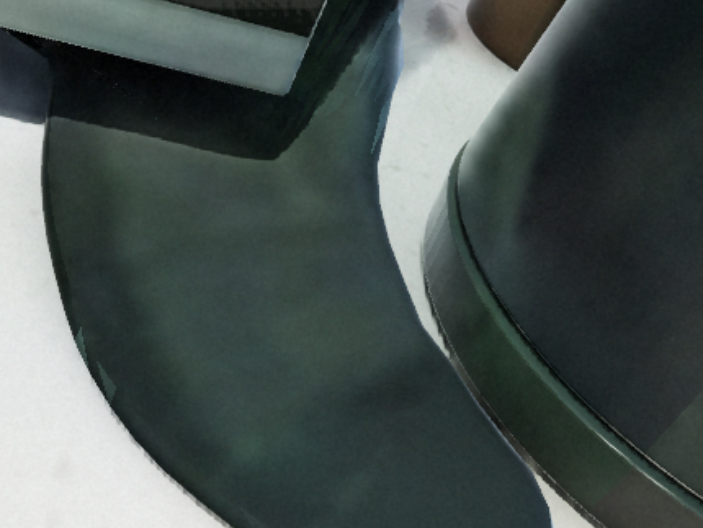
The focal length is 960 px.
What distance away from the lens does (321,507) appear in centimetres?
17.1

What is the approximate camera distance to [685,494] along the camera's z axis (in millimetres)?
186

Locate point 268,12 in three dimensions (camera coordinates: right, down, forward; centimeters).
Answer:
(-1.7, -5.2, 19.4)

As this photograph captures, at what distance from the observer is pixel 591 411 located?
191 millimetres

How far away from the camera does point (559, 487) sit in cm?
20.3

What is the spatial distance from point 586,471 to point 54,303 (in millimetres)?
104

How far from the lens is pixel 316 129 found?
9.31 inches

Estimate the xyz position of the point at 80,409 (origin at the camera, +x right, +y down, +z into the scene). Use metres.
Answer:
(-0.048, 0.026, 0.168)

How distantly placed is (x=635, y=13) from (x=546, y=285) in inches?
2.05

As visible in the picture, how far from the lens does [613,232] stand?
0.181 m

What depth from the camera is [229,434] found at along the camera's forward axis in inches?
6.80

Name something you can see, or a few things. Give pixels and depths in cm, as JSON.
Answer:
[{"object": "dark curved slab", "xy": [214, 296], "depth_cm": 19.7}]

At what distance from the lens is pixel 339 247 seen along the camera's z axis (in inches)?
8.67
